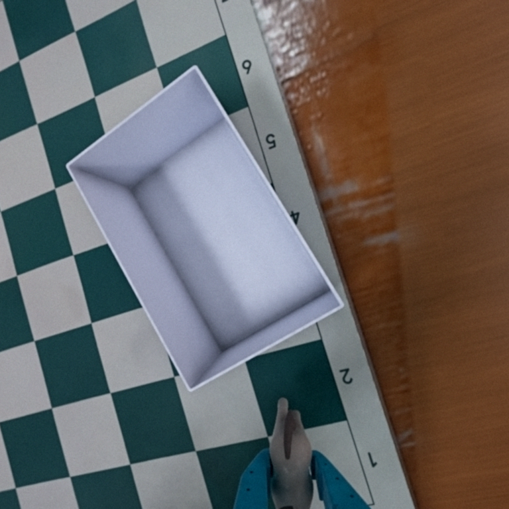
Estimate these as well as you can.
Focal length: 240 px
The white box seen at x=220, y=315 appears at a camera distance of 171 millimetres.
In the gripper frame, the vertical correction needed to align with the white box is 71 millimetres up.
Laterally, the white box lies away from the gripper tips by 42 millimetres to the left.
